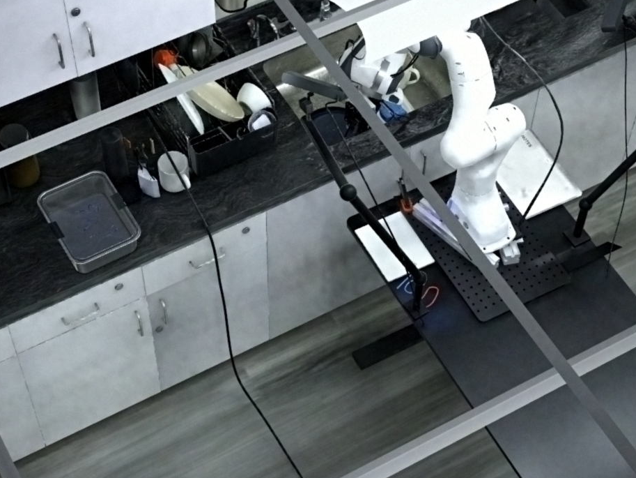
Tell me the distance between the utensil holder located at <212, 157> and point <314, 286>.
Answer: about 0.75 m
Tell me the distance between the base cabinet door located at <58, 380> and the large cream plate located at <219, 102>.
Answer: about 0.94 m
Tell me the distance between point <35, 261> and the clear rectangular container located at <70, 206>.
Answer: about 0.18 m
